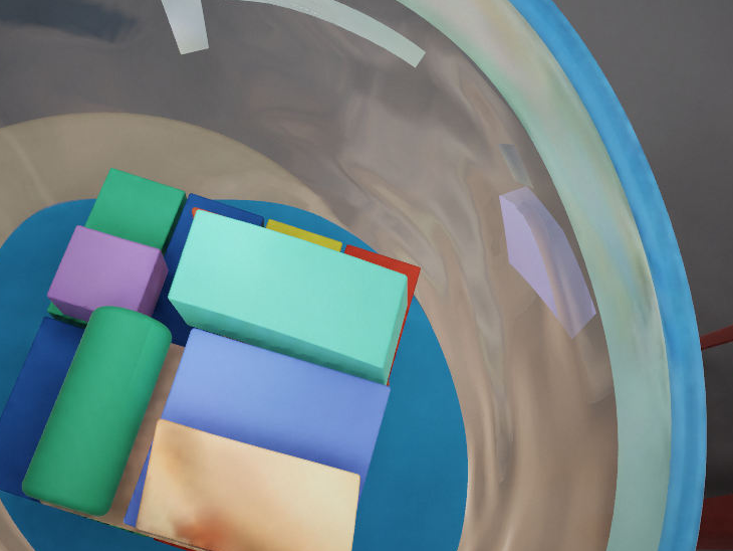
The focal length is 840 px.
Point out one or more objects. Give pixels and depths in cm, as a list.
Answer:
- peach block (184,500): 28.2 cm
- green cylinder (90,453): 29.0 cm
- purple block (80,279): 34.6 cm

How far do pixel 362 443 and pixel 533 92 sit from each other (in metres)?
0.141

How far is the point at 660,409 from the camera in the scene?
212 millimetres

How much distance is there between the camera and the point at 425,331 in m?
0.469

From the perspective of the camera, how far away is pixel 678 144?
4.324 feet

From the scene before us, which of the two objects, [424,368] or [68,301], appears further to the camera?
[424,368]

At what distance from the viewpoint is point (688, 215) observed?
1.281 meters

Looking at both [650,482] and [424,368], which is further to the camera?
[424,368]

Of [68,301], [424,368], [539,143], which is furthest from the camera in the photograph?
[424,368]

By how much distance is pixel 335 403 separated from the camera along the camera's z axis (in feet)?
1.031

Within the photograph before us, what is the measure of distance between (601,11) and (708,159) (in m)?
0.300

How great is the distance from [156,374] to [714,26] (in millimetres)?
1343

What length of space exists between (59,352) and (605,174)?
24.9 cm

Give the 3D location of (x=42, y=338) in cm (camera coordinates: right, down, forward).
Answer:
(-14.2, 2.8, 36.7)

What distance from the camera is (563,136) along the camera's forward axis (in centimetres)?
24.6

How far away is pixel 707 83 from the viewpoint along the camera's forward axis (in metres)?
1.358

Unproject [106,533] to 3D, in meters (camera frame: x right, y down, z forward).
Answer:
(-0.130, 0.129, 0.420)

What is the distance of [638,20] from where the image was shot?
1.383 meters
